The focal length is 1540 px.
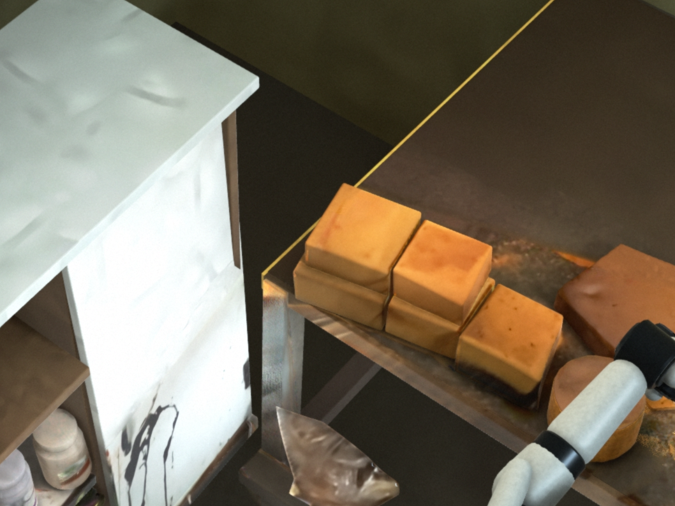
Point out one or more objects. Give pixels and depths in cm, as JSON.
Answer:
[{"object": "crumpled plastic bag", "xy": [325, 468], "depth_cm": 250.8}, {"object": "jar", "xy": [60, 460], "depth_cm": 215.8}, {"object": "orange block", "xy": [423, 272], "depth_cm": 221.2}]

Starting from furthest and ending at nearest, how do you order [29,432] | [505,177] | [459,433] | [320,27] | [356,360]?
1. [320,27]
2. [459,433]
3. [356,360]
4. [505,177]
5. [29,432]

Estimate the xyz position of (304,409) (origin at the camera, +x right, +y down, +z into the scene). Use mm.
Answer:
(-59, 284, 2778)

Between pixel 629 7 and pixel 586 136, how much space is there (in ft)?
1.129

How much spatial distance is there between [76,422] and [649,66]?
118.5 centimetres

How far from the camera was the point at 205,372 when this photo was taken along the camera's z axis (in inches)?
93.97

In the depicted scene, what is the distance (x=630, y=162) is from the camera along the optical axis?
2.534 m

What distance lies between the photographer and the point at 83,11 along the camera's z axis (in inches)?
81.74

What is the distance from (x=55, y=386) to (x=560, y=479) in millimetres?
685

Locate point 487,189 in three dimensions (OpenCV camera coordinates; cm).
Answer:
(24.3, -10.2, 248.5)

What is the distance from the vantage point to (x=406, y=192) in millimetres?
2477

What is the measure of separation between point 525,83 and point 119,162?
968 millimetres

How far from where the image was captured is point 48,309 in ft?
6.535

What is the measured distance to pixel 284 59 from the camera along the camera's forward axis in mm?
3721

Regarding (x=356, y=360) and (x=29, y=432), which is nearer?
(x=29, y=432)

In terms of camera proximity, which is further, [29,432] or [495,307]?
[495,307]

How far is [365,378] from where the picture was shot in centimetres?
284.7

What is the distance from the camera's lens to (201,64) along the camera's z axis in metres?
2.018
